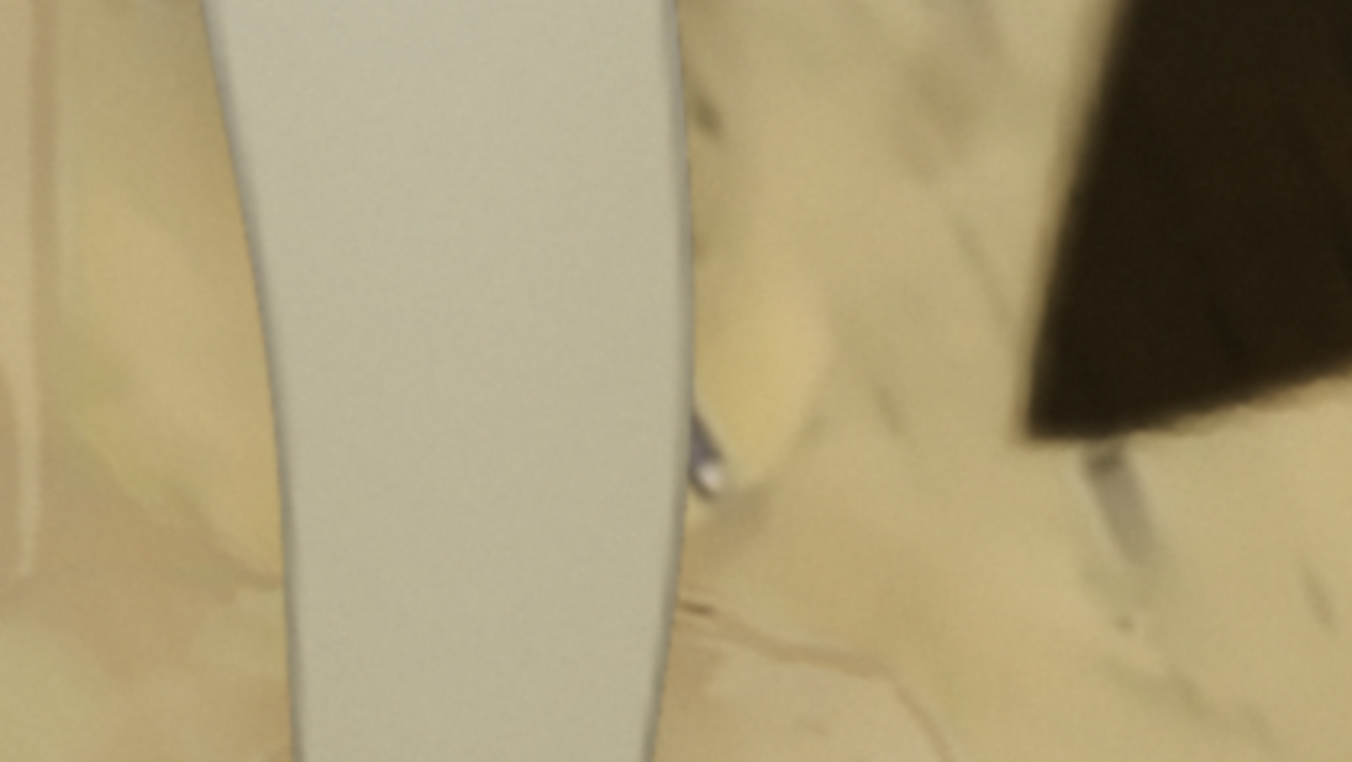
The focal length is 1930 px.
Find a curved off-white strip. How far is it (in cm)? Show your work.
Pixel: (508, 563)
Endpoints: (258, 304), (692, 245)
Size in pixels = sqrt((692 - 258)^2 + (304 - 245)^2) = 438 px
True size ≈ 2.2 cm
Depth = focal length * true size / size in pixels = 1930 * 2.2 / 438 = 9.7 cm
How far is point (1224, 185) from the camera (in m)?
0.095
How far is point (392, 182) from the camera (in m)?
0.094
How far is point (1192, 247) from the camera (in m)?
0.097
